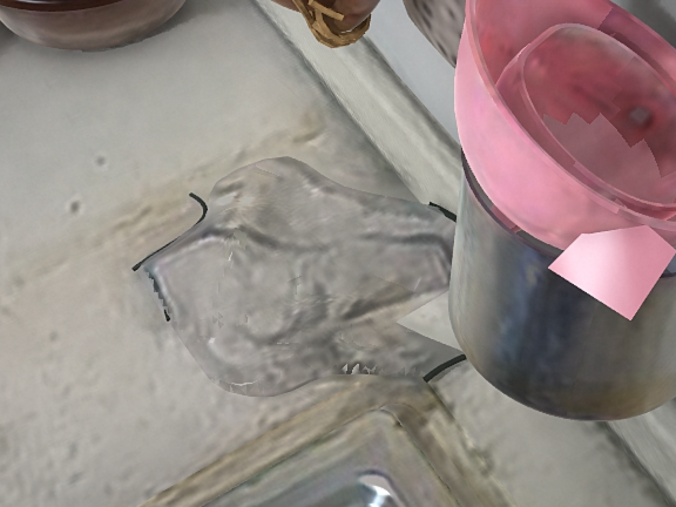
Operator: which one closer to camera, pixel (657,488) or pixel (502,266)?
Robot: pixel (502,266)
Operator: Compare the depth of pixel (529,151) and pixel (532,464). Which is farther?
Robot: pixel (532,464)
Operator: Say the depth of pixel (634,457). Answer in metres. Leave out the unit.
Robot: 0.562
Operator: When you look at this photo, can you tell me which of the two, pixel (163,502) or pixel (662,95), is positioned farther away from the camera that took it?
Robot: pixel (163,502)
